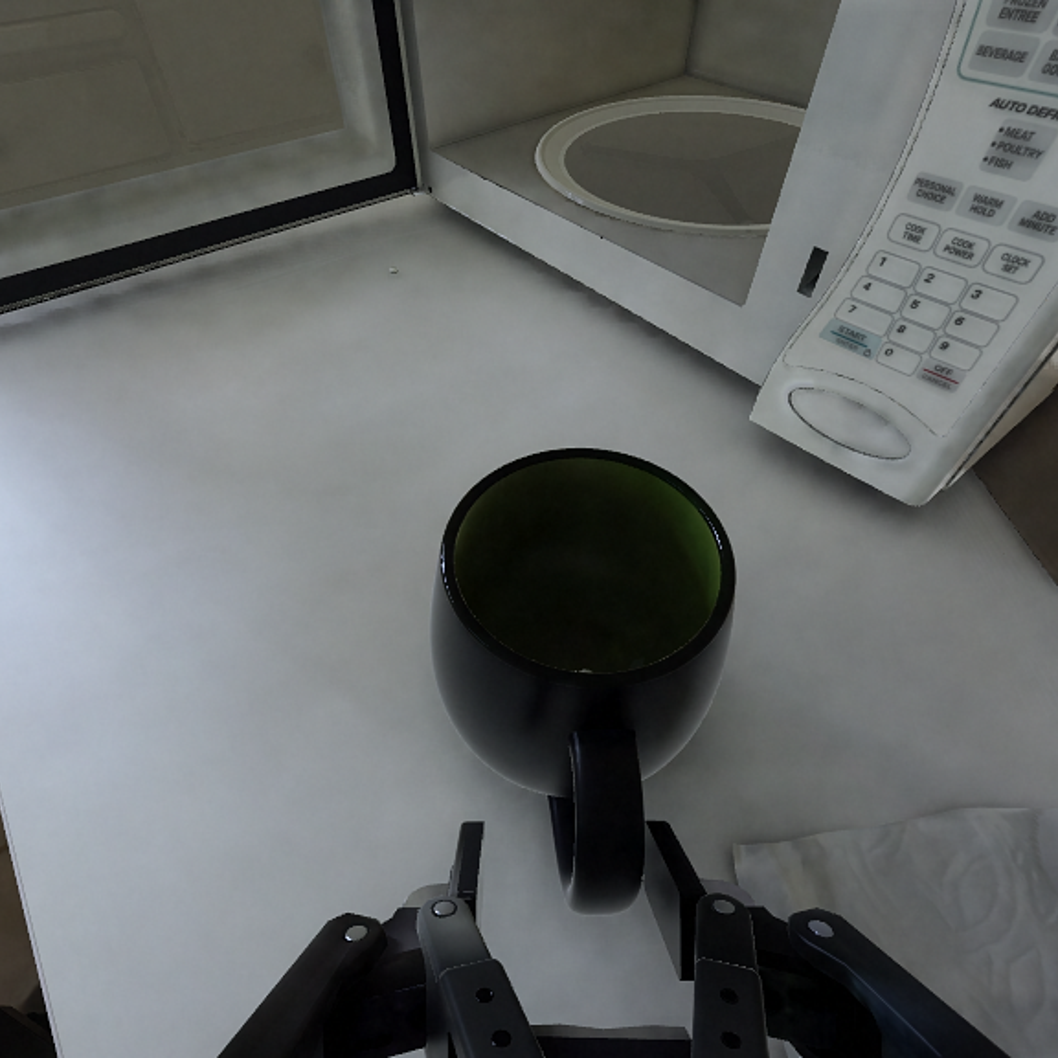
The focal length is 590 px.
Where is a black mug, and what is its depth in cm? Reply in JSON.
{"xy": [511, 616], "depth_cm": 26.5}
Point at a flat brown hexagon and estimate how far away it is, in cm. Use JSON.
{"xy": [1046, 476], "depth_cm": 34.4}
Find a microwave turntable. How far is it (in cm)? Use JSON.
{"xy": [728, 191], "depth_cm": 47.5}
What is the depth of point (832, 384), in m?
0.301
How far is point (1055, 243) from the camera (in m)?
0.213
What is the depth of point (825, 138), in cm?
28.0
